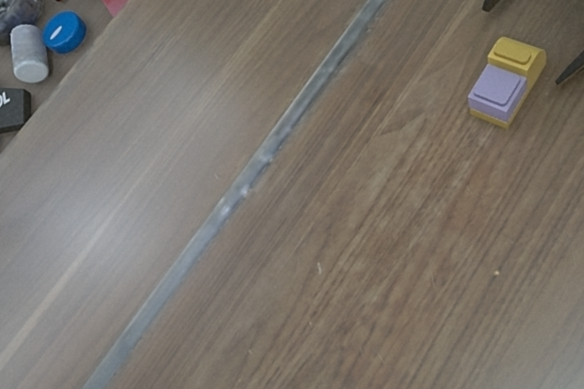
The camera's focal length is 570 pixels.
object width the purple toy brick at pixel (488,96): 3.7 cm
